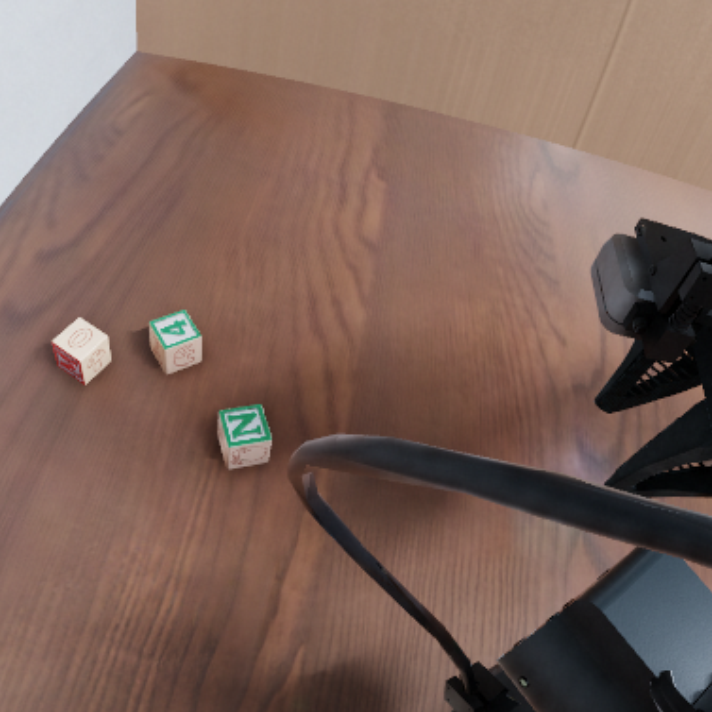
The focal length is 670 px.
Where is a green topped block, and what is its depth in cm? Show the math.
Position in the image: (170, 348)
Opposite edges: (167, 315), (184, 367)
Span in the image = sqrt((184 - 167)^2 + (367 - 315)^2) = 55 px
Physical span: about 4.1 cm
Distance = focal length * physical span / span in the image = 670 * 4.1 / 55 = 49.9 cm
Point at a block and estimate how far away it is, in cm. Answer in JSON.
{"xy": [240, 425], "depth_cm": 41.9}
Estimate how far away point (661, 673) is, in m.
0.134
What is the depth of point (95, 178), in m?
0.634
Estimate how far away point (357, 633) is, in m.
0.353
